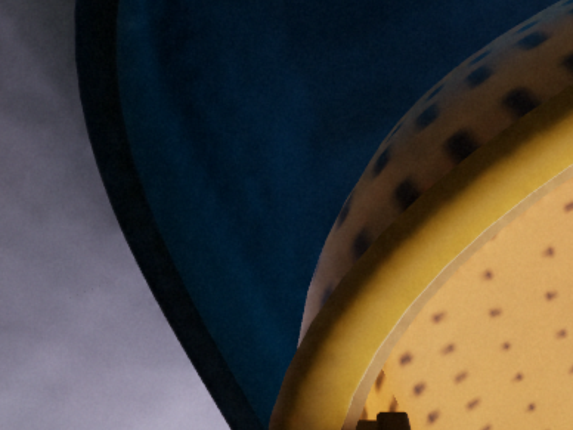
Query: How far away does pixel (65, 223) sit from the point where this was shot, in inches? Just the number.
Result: 13.6
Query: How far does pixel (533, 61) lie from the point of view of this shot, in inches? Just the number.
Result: 6.3
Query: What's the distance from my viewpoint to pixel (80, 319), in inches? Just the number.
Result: 14.2
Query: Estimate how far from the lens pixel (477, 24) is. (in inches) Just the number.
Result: 13.5
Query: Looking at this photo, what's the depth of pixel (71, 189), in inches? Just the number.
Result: 13.4
